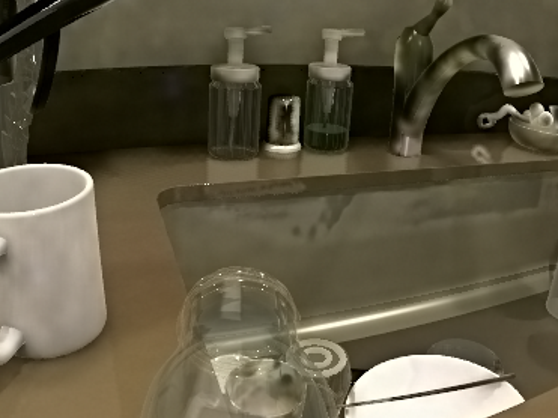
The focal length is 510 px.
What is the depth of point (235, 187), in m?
0.572
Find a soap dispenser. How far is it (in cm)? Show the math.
Position in the image: (321, 104)
Opposite edges: (321, 150), (339, 30)
Span in the image = √((339 - 321)² + (150 - 30)²) = 121 px
True span ≈ 16.1 cm
Distance from the camera = focal length × true span / span in the image = 510 × 16.1 / 121 = 67.9 cm
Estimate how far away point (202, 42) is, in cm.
65.9
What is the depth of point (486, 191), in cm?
68.4
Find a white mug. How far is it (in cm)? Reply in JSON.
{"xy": [53, 223], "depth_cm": 25.8}
